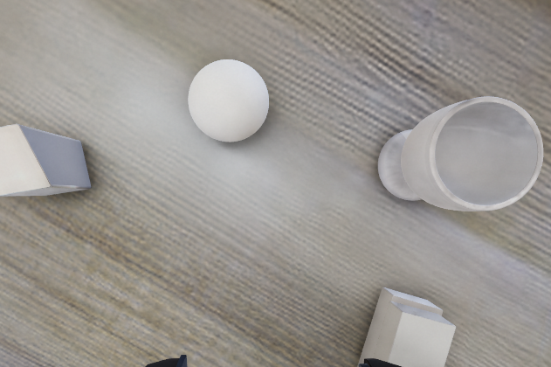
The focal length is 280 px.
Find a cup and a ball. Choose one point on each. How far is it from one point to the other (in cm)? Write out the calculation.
Cup: at (500, 135), depth ≈ 12.9 cm
Ball: at (229, 96), depth ≈ 13.2 cm
Gap across the image ≈ 12.6 cm
Depth gap = 13.2 - 12.9 = 0.3 cm
Total distance = √(gap across the image² + depth gap²) = √(12.6² + 0.3²) = 12.6 cm
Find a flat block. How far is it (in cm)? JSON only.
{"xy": [397, 345], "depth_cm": 14.7}
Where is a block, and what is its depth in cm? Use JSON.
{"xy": [34, 171], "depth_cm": 13.9}
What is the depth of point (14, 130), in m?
0.13
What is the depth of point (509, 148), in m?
0.13
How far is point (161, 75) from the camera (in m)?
0.17
